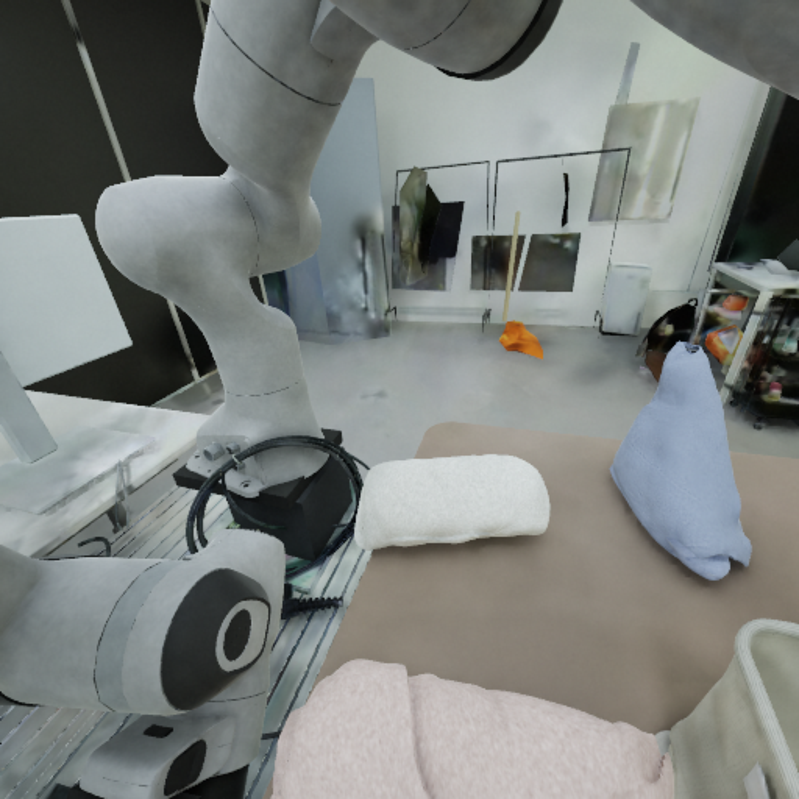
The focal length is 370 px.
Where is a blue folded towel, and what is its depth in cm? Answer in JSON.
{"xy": [664, 472], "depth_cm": 43.1}
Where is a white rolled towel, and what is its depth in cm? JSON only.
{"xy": [403, 520], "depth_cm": 40.7}
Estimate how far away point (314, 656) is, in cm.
48.3
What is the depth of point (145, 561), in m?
0.292
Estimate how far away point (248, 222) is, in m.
0.403
